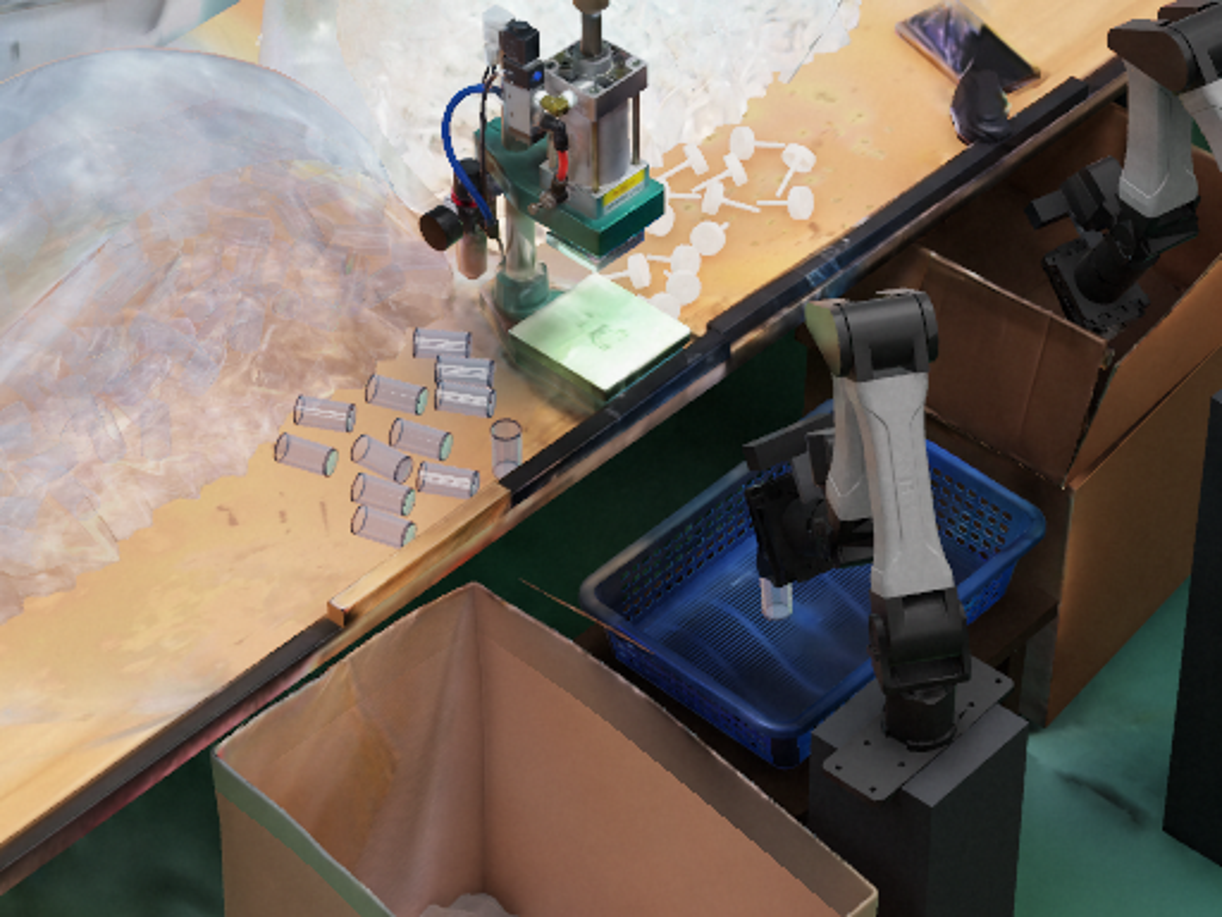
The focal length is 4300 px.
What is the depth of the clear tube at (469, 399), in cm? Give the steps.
Actual size ≈ 6.1 cm
Edge pixels: (434, 394), (496, 404)
Size in the image = √((496 - 434)² + (404 - 394)²) = 63 px
Distance from the camera = focal length × actual size / size in the image = 4300 × 6.1 / 63 = 416.3 cm
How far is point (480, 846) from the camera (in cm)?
436.8
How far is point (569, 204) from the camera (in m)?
4.091
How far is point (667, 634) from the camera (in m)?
4.257
